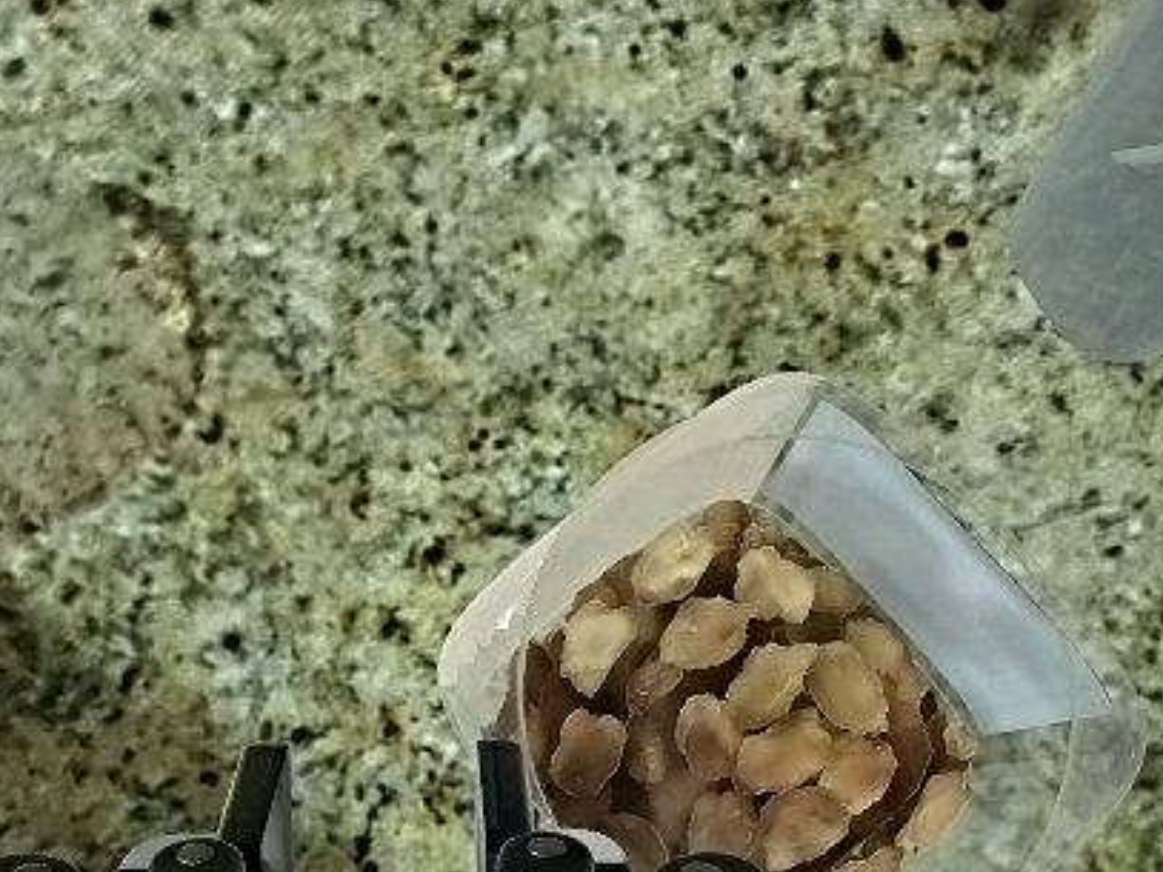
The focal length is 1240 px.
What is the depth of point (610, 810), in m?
0.347
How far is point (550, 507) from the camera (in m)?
0.405
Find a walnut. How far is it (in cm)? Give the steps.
Position in the image: (718, 633)
Edge pixels: (668, 626), (745, 641)
Span in pixels = sqrt((745 - 668)**2 + (641 - 626)**2) = 78 px
Physical span ~ 2.1 cm
Distance from the camera = focal length * physical span / span in pixels = 1240 * 2.1 / 78 = 33.4 cm
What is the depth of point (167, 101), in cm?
44.9
